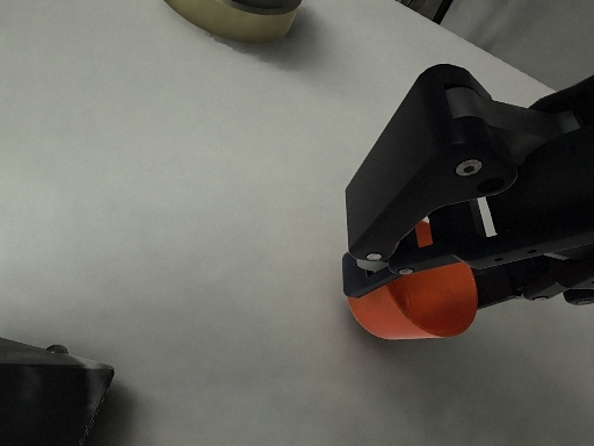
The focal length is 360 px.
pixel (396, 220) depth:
9.8 cm.
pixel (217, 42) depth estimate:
25.8 cm.
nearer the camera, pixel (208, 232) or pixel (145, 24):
Pixel (208, 232).
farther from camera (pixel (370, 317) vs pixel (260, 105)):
Pixel (260, 105).
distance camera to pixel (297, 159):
23.8 cm.
